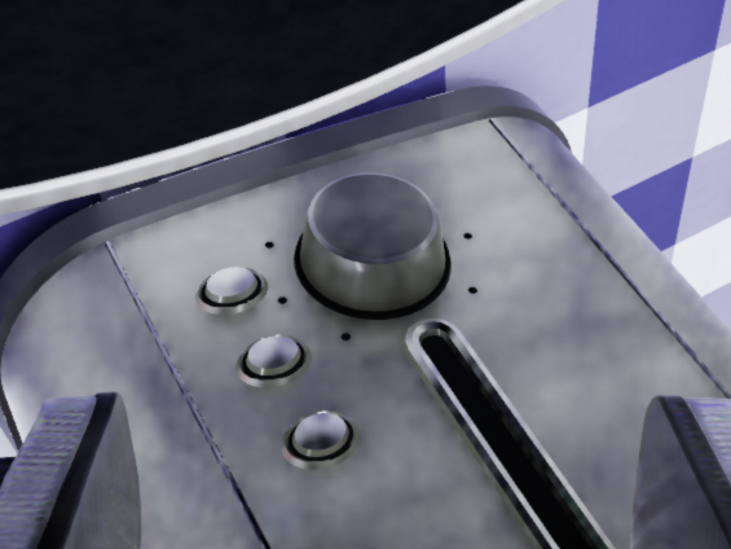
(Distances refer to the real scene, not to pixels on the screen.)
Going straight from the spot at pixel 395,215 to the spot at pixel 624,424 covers 5.7cm.
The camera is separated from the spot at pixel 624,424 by 18.8cm.
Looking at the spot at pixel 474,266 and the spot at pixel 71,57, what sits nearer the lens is the spot at pixel 71,57.
